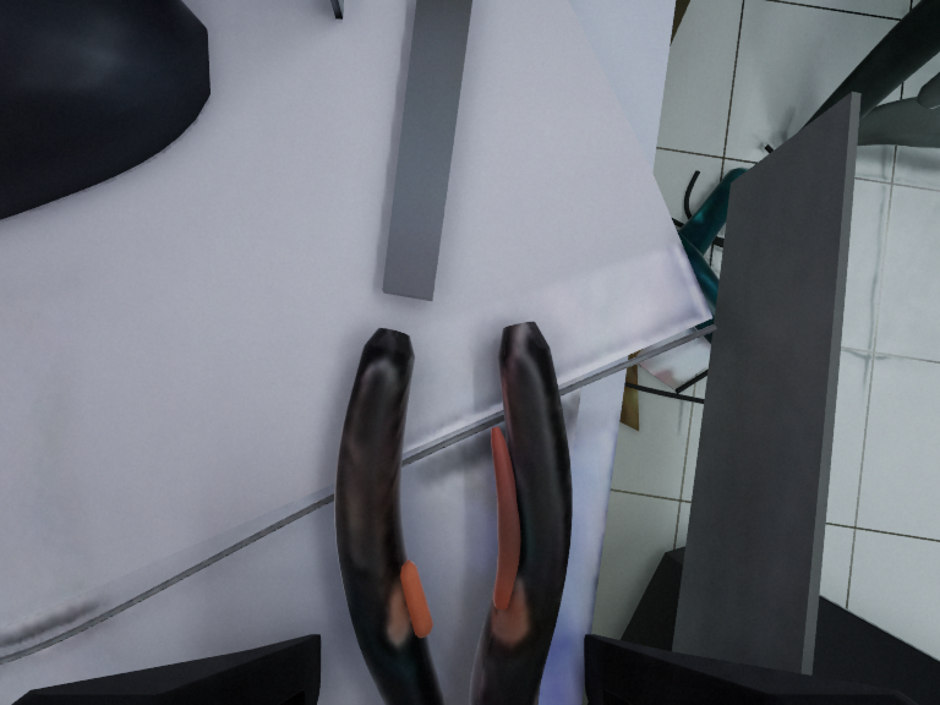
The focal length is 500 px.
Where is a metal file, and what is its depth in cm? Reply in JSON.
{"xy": [437, 78], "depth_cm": 13.0}
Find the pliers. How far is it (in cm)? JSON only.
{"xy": [533, 518], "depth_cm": 11.4}
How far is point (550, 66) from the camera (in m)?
0.137
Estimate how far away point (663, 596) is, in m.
0.755
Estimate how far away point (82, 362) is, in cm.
13.2
